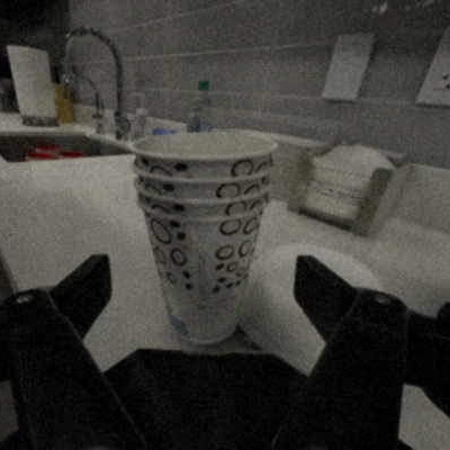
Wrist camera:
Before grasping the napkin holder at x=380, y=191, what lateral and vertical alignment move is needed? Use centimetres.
right by 26.4 / up by 1.4
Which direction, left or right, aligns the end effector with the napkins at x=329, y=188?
right
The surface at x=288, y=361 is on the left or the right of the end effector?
right
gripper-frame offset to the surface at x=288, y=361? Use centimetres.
right by 6.4 / down by 8.8 / forward by 3.2
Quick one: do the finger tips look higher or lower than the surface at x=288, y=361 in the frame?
higher
